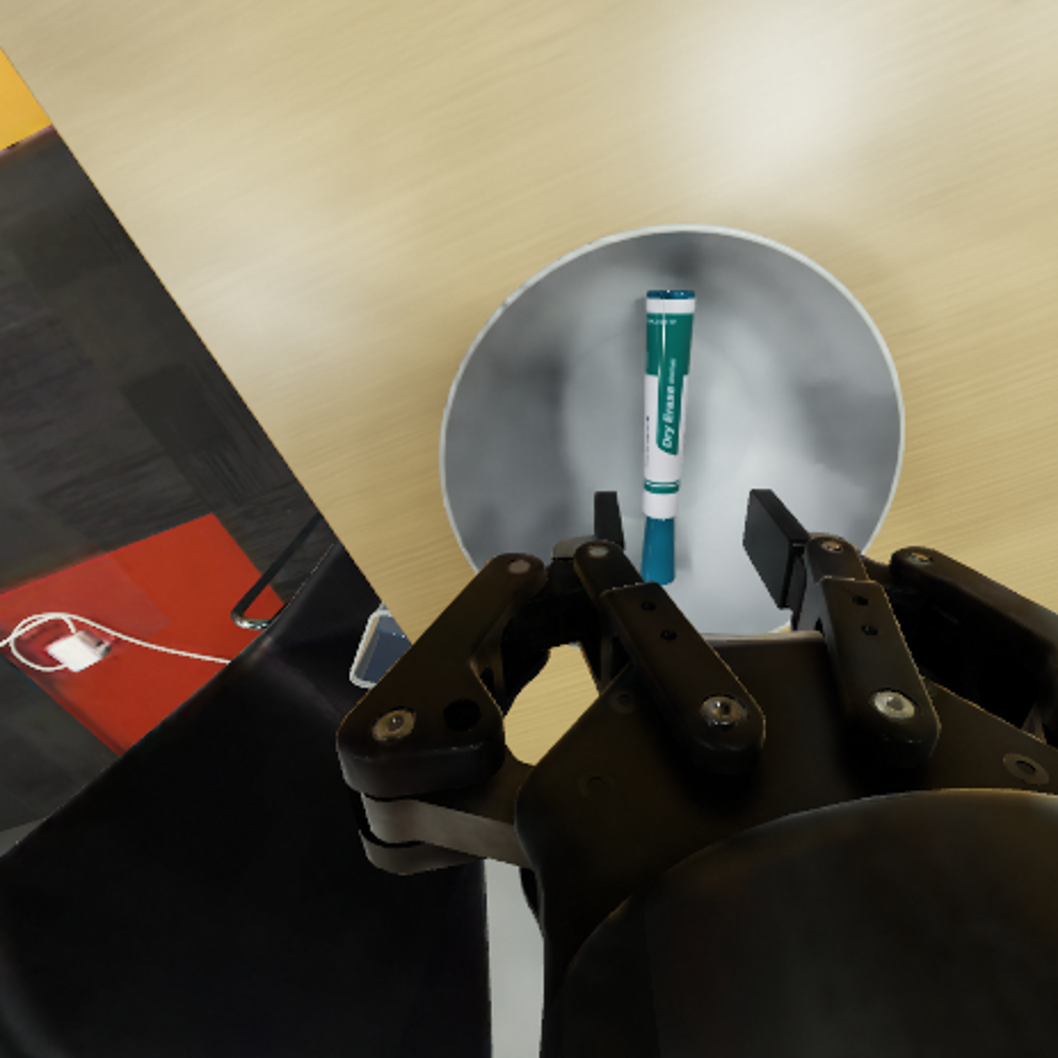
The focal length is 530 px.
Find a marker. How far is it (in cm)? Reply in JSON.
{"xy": [661, 503], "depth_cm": 23.4}
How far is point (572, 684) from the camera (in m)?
0.324
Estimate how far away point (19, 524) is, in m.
1.058
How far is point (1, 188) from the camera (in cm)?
81.5
